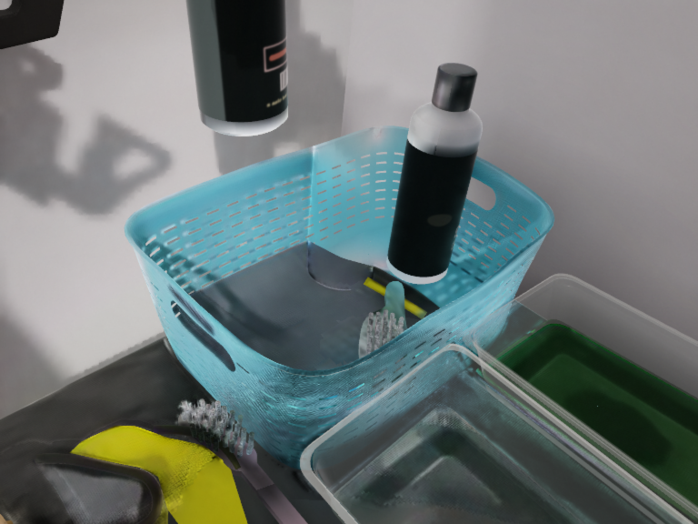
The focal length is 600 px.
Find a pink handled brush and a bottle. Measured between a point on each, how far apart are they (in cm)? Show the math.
Pink handled brush: at (275, 504), depth ≈ 32.6 cm
Bottle: at (228, 48), depth ≈ 30.5 cm
Difference across the image ≈ 24.0 cm
Depth difference = 32.6 − 30.5 = 2.1 cm
Total distance = √(difference across the image² + depth difference²) = √(24.0² + 2.1²) = 24.1 cm
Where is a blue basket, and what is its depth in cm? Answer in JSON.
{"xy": [466, 286], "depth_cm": 49.3}
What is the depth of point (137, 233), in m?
0.384
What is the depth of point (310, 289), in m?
0.456
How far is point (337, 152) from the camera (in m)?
0.494
